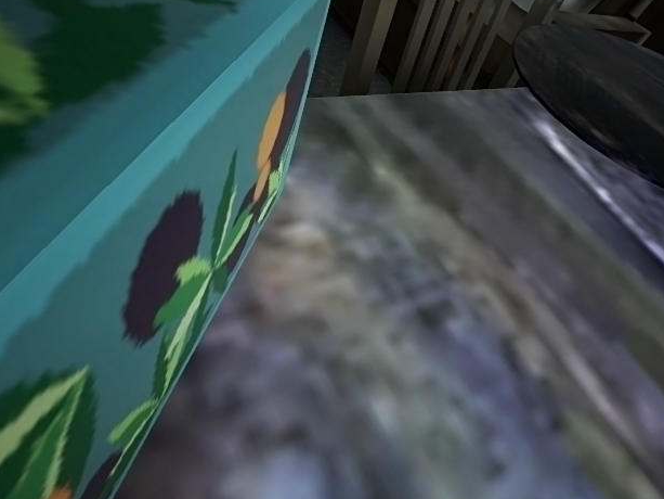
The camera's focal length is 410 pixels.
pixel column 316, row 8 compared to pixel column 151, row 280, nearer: Pixel column 151, row 280
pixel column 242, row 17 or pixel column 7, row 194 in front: Pixel column 7, row 194
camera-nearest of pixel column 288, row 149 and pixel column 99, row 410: Pixel column 99, row 410
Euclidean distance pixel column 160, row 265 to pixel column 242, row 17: 4.7 centimeters
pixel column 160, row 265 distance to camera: 7.1 centimeters
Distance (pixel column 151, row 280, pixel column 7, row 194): 3.2 centimeters
